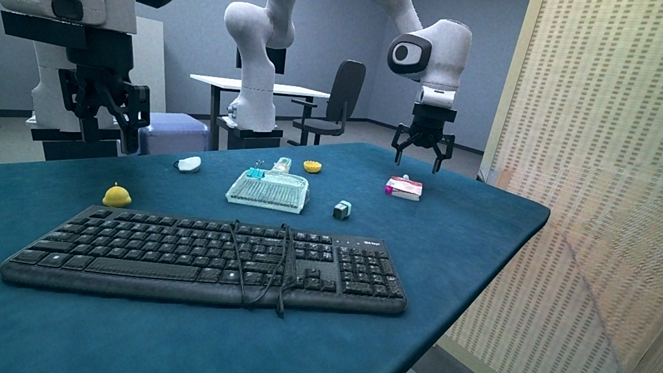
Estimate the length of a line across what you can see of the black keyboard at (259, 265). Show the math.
Real size ≈ 43.8 cm
Opposite edges: (38, 239), (401, 282)
Size in pixels = √((401 − 38)² + (282 − 239)²) = 366 px
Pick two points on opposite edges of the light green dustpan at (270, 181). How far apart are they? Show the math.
Real size ≈ 14.3 cm
Opposite edges: (239, 176), (309, 188)
Size in pixels = √((309 − 239)² + (188 − 176)²) = 71 px
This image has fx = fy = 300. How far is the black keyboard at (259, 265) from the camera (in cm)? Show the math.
Distance = focal length × real size / size in pixels = 300 × 43.8 / 366 = 35.9 cm
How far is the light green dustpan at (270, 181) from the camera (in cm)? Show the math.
Distance = focal length × real size / size in pixels = 300 × 14.3 / 71 = 60.4 cm
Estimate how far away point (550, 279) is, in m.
0.92
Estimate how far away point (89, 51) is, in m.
0.38
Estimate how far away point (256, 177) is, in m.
0.61
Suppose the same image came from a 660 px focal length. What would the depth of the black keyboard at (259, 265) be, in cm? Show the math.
Distance = focal length × real size / size in pixels = 660 × 43.8 / 366 = 79.0 cm
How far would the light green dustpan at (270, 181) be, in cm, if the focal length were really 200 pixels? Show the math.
Distance = focal length × real size / size in pixels = 200 × 14.3 / 71 = 40.3 cm
